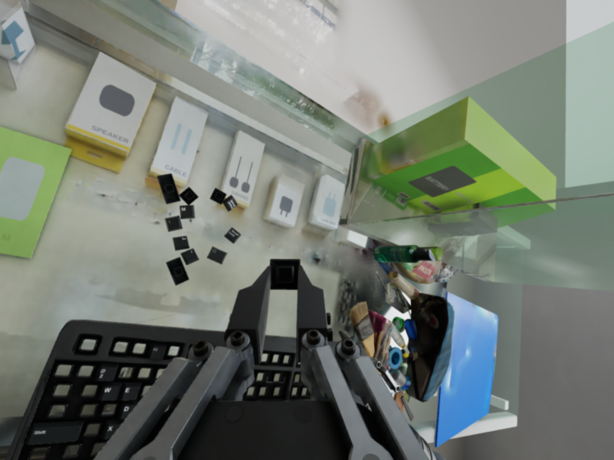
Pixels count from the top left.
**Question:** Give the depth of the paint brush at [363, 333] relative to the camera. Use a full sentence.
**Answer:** Measured from the camera, the paint brush at [363, 333] is 0.524m away.

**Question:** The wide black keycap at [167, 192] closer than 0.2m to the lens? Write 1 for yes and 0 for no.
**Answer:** 0

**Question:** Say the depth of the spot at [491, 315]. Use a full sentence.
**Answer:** Relative to the camera, the spot at [491, 315] sits at a depth of 0.841m.

